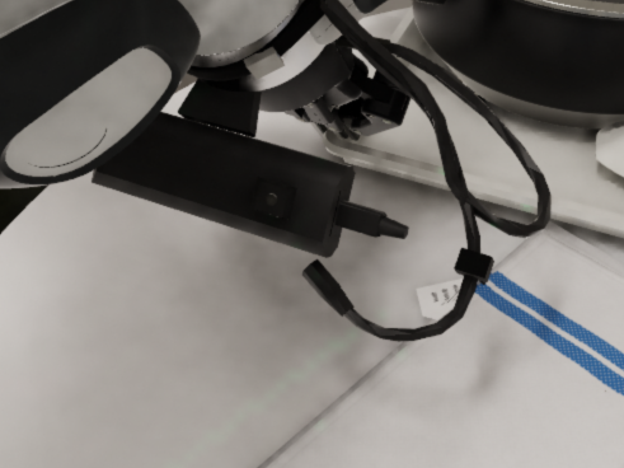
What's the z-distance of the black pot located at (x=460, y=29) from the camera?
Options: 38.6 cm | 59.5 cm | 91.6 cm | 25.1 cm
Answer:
59.5 cm
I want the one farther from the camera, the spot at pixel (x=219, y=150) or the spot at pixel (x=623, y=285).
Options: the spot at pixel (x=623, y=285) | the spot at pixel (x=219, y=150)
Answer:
the spot at pixel (x=623, y=285)
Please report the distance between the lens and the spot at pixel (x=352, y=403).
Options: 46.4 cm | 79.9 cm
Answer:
46.4 cm
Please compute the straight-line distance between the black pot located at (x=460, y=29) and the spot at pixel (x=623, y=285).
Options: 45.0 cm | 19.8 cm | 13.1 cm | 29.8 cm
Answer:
19.8 cm
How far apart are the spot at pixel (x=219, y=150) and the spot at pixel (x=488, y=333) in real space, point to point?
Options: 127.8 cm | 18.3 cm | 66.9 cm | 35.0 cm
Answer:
18.3 cm
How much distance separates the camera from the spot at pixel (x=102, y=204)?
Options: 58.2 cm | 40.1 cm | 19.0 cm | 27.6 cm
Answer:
58.2 cm
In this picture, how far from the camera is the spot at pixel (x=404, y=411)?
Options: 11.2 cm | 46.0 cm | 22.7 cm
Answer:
46.0 cm
